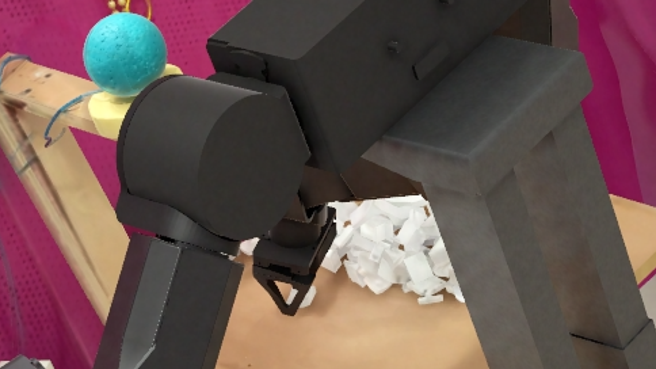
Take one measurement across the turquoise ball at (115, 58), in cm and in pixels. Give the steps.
Real size ≈ 8.5 cm
Endpoints: (90, 78), (157, 28)
Size in the image = √((157 - 90)² + (78 - 28)²) = 84 px
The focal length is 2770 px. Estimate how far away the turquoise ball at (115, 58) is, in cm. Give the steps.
Depth = focal length × real size / size in the image = 2770 × 8.5 / 84 = 280.3 cm
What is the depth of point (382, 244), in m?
3.057
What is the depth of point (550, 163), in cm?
235.3
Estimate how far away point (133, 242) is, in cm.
226.1
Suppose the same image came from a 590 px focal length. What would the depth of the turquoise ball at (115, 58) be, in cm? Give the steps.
Depth = focal length × real size / size in the image = 590 × 8.5 / 84 = 59.7 cm
